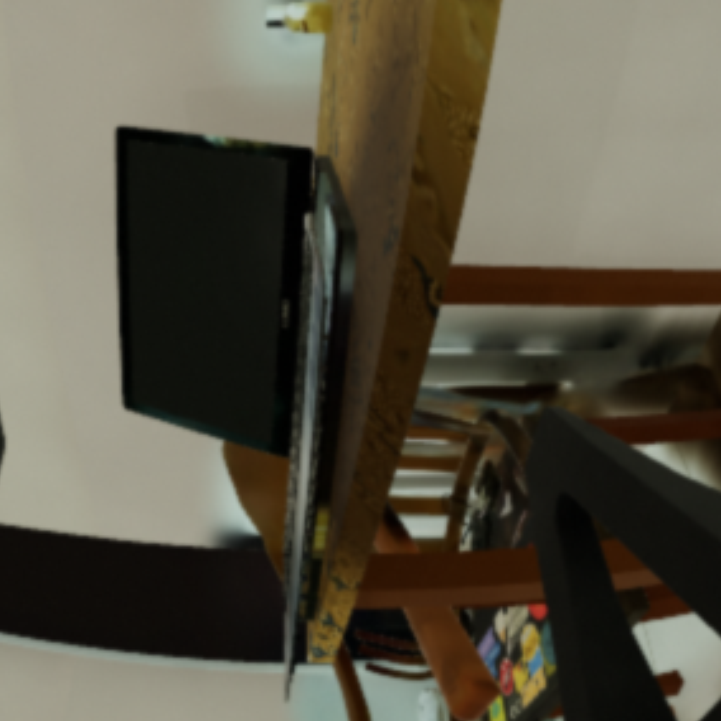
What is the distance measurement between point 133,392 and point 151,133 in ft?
1.092

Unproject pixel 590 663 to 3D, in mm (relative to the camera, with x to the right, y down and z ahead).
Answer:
(34, 45, 97)

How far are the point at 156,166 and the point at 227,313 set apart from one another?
180 millimetres

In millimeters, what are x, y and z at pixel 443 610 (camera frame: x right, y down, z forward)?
(94, 272, 750)

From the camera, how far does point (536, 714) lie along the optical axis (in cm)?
94.9

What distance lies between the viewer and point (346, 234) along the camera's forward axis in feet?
1.514

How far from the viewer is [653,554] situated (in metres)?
0.082

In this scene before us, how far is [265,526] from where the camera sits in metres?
1.306

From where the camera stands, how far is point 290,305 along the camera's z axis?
2.473 feet

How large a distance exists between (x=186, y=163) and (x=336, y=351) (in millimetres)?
341

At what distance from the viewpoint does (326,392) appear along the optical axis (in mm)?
510

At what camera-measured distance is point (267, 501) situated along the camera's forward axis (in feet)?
4.132

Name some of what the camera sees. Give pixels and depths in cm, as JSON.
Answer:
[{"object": "keyboard assembly", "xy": [318, 427], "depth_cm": 46.6}]

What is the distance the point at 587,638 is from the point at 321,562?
0.508 metres

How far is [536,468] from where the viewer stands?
119 mm
